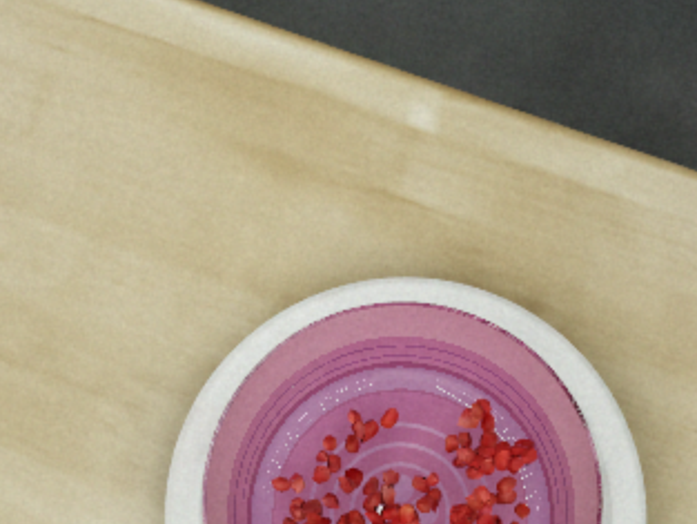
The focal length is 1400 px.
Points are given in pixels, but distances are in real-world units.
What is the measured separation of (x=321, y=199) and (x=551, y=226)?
0.268 feet

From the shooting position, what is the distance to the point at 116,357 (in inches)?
19.08

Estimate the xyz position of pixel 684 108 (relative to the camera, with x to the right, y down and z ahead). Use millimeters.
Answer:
(361, -164, 1518)

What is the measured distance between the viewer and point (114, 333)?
0.487 meters

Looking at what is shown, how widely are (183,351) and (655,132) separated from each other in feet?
3.637

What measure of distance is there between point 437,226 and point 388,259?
21 mm

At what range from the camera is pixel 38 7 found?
0.527m

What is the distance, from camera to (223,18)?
1.718 ft

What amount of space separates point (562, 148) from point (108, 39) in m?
0.171

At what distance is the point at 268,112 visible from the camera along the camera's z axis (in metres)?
0.512

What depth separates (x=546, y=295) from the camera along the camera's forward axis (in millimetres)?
488

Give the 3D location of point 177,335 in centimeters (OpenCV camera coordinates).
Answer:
(-6.0, 2.6, 48.7)

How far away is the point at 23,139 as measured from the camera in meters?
0.511

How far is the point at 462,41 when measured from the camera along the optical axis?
1549 millimetres

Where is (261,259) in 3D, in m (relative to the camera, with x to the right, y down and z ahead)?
(-0.031, -0.001, 0.494)

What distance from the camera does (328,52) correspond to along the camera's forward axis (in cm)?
51.9
